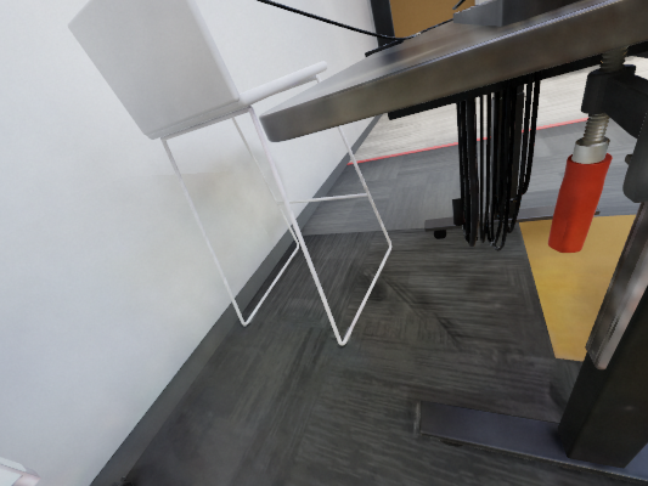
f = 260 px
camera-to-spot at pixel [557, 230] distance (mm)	196
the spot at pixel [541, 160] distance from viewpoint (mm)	1360
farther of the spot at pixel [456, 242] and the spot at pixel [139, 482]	spot at pixel [456, 242]
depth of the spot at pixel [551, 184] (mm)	1184
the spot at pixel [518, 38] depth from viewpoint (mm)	103
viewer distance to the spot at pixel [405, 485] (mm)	565
